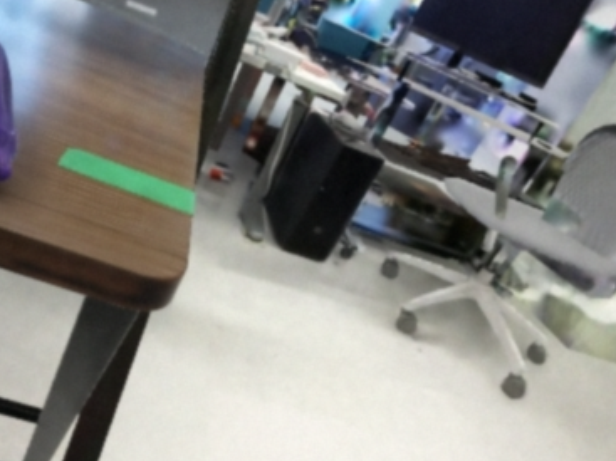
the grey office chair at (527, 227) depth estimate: 1.86 metres.
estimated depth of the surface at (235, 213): 2.04 metres.
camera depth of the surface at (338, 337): 1.62 metres.
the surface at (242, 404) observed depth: 1.18 metres.
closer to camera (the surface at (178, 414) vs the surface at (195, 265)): The surface at (178, 414).
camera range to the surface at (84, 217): 0.19 metres.
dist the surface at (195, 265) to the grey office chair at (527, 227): 1.08 metres.
